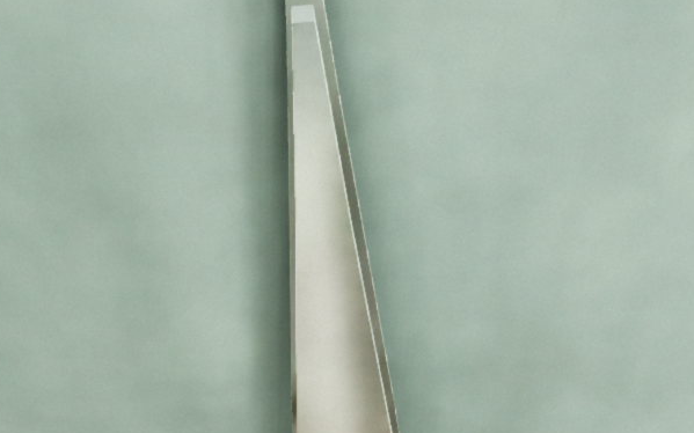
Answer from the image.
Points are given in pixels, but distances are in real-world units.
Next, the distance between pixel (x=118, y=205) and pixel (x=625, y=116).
26mm
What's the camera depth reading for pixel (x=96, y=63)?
67mm
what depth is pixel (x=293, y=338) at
79mm
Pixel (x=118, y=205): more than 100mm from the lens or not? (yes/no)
no
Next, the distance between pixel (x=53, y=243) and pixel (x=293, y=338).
14mm
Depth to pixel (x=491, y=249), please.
78mm
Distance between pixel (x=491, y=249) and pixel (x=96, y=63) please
24mm
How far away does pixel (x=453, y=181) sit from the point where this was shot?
74mm
